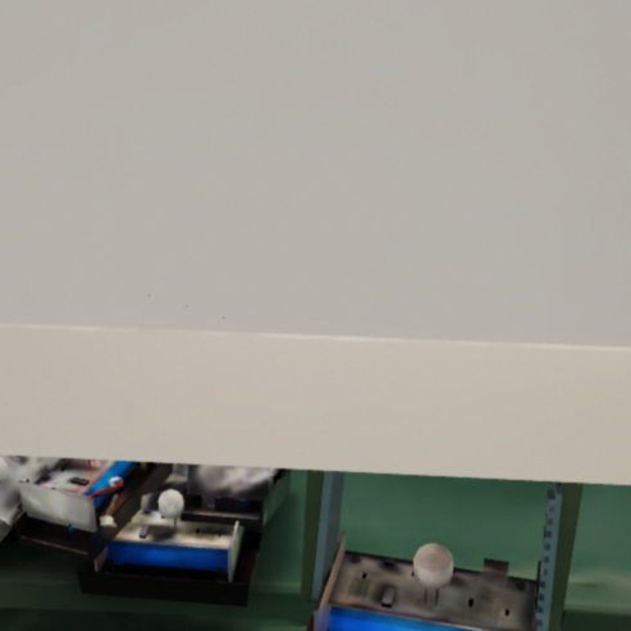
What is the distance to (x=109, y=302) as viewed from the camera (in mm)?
215

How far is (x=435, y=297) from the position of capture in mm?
210

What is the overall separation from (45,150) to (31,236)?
18 mm

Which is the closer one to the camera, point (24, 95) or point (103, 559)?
point (24, 95)

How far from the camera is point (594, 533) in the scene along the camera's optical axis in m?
0.61

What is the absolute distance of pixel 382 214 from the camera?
0.20 metres

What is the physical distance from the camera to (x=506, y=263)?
207 millimetres

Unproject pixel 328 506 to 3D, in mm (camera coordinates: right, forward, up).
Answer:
(4, 357, -63)

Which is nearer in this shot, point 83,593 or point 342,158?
point 342,158

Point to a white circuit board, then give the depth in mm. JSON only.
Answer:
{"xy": [362, 572], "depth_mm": 376}

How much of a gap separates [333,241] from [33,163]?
0.06 meters

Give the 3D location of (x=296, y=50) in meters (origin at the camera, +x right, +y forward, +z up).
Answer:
(-0.003, 0.193, 0.047)

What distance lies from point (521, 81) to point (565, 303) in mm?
44

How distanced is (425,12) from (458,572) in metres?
0.24

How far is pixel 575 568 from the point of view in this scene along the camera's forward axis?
57.7 centimetres

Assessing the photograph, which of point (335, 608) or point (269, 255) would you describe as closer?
point (269, 255)

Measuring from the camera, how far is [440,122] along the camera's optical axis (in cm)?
19.7

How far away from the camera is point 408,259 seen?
8.17 inches
